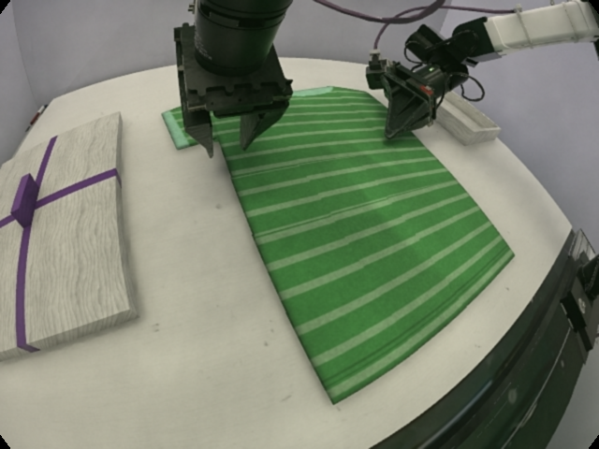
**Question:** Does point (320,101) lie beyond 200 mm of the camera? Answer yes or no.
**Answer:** yes

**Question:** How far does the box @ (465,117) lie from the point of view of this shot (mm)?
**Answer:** about 540 mm

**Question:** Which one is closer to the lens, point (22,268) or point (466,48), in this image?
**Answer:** point (22,268)

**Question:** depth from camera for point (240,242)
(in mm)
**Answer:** about 211 mm

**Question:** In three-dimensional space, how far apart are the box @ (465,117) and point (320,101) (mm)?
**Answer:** about 451 mm

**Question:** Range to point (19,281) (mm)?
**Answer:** about 118 mm

